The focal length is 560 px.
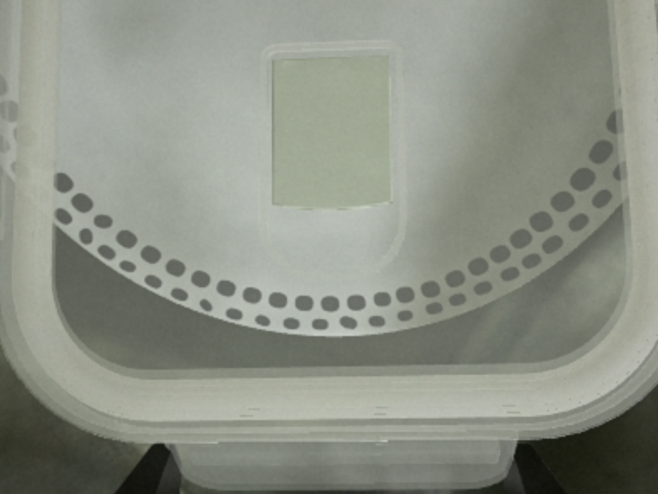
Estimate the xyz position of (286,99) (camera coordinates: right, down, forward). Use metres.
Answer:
(-0.008, -0.028, 0.108)

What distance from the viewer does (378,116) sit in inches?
4.15

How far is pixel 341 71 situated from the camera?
10.7 centimetres

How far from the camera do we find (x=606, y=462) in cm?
20.3

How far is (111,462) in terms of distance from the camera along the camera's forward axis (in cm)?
27.8

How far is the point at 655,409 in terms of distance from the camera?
0.618 ft

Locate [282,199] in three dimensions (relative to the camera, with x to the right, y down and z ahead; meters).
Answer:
(-0.009, -0.009, 0.106)

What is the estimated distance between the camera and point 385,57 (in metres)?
0.106

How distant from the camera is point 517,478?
105mm

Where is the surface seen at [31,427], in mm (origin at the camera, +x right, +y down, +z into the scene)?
(-141, 85, 279)

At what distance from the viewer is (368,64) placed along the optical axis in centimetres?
10.6

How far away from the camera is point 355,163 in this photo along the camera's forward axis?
0.346 feet
